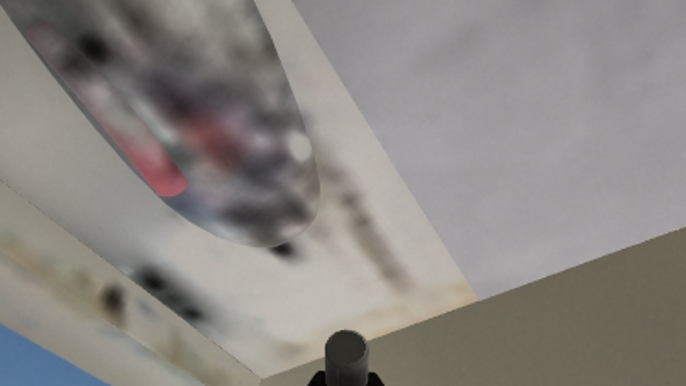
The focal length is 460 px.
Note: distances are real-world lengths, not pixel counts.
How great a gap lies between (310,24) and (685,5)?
0.080 m

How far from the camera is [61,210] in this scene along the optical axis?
13.9 centimetres

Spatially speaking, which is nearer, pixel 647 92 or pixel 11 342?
pixel 647 92

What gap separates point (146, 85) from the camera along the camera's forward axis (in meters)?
0.109

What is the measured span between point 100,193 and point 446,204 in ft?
0.332

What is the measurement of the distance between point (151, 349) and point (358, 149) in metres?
0.098

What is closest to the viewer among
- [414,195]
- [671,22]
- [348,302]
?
[671,22]

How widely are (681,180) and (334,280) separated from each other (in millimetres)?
107

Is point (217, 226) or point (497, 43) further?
point (217, 226)

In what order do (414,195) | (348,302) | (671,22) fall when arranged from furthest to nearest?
(348,302) > (414,195) > (671,22)

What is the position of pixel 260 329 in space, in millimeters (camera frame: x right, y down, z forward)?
(-32, 52, 173)

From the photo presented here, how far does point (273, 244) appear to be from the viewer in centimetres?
14.3

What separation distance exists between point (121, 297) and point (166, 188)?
5.2 centimetres

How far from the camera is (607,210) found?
13.8cm

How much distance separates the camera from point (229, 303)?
164 mm

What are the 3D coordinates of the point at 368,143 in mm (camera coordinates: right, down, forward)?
(7, -13, 125)

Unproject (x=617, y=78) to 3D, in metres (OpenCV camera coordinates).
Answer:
(0.065, -0.027, 0.112)

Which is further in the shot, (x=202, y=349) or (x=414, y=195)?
(x=202, y=349)

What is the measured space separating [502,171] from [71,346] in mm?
148

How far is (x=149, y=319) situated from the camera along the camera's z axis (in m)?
0.157

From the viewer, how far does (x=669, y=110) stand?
118 mm

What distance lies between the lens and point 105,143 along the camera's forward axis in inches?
4.92

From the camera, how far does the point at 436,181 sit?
0.130m
